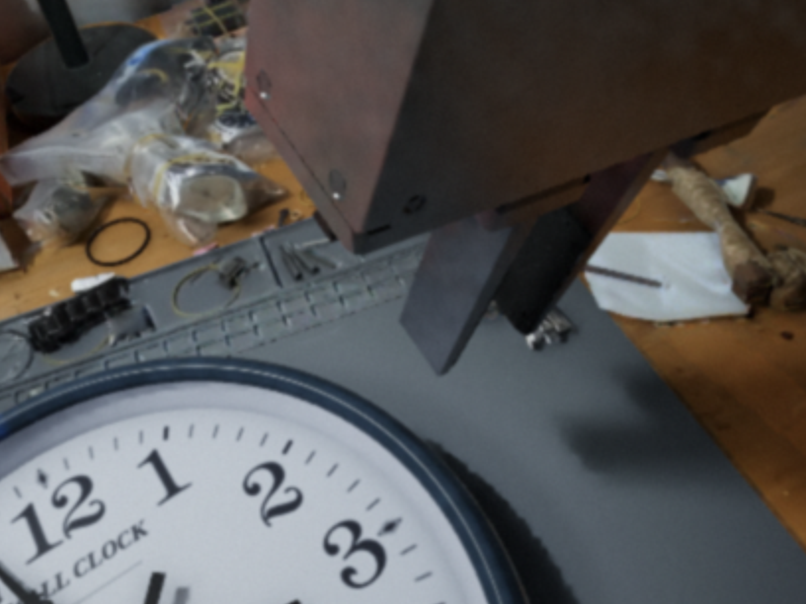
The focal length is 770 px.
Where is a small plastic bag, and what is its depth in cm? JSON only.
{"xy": [42, 224], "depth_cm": 41.8}
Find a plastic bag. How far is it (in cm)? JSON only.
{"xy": [97, 141], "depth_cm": 42.5}
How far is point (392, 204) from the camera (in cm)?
12.5
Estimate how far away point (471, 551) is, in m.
0.244
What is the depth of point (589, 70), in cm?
12.4
